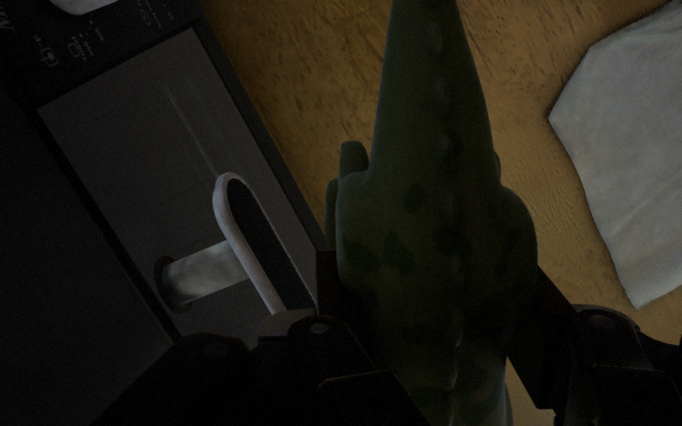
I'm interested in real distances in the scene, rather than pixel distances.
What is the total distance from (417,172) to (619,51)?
0.30m

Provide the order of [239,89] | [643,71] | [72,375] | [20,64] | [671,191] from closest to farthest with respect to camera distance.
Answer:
1. [20,64]
2. [72,375]
3. [239,89]
4. [643,71]
5. [671,191]

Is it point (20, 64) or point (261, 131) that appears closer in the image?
point (20, 64)

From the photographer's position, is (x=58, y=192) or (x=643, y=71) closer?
(x=58, y=192)

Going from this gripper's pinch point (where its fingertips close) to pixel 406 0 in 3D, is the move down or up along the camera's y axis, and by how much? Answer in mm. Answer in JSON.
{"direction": "up", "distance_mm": 63}

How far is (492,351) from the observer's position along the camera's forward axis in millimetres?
139

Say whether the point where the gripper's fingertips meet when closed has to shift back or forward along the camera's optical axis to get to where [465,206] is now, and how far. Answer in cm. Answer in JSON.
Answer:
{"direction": "back", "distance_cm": 4.0}

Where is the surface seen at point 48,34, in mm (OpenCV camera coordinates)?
(-88, -53, 209)

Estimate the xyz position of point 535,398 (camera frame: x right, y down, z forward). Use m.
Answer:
(0.040, 0.038, 0.144)

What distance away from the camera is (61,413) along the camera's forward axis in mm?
217

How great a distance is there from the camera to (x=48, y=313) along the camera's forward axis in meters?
0.20

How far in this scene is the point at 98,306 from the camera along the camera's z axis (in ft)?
0.67

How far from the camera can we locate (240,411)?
11.7 centimetres

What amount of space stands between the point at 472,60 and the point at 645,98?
296 millimetres

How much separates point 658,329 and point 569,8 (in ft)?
0.71

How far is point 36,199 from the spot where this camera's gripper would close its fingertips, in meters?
0.11

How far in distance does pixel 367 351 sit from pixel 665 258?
1.146 ft

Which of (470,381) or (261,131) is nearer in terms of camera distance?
(470,381)

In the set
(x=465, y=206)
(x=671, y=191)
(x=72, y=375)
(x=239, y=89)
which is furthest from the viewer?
(x=671, y=191)

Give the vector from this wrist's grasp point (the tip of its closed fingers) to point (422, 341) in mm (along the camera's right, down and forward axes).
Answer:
(-3, 7, -39)

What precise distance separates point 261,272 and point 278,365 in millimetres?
73

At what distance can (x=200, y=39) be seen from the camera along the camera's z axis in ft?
1.08

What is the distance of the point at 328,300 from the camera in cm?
14.2

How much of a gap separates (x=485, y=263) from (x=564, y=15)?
295 millimetres

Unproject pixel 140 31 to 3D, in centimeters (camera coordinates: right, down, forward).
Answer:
(-7.8, -7.1, 27.1)

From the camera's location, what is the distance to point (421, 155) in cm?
13.6

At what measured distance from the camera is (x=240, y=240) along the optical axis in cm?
19.1
